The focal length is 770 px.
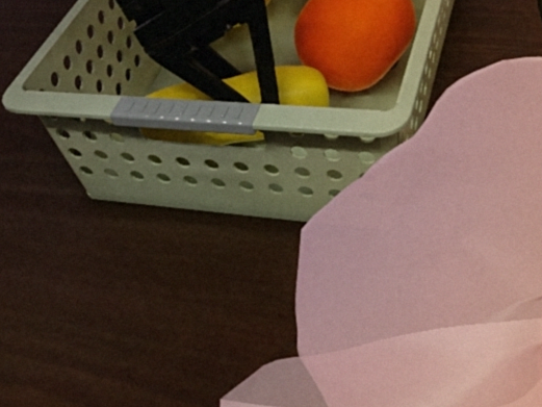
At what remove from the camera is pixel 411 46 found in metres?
0.51

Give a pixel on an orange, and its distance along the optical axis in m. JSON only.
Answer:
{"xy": [335, 44], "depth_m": 0.436}

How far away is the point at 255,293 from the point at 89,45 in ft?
0.60

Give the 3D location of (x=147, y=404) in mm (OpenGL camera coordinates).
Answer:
(-57, -92, -354)

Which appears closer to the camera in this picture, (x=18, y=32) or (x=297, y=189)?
(x=297, y=189)

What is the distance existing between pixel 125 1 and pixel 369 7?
13.5 centimetres

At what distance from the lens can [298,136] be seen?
1.201 ft

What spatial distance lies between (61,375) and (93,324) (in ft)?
0.10

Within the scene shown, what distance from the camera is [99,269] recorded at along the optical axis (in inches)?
16.48

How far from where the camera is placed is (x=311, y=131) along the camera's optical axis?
340 millimetres

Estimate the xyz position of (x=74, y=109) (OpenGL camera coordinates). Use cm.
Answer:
(-9.6, 4.6, -37.9)

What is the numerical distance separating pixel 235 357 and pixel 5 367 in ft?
0.39

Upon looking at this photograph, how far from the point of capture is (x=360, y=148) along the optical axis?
359 mm

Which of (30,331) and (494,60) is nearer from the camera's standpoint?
(30,331)

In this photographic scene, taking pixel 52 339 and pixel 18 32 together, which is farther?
pixel 18 32

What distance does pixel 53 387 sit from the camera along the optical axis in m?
0.37

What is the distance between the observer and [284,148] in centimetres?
37.4

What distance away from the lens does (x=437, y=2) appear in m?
0.39
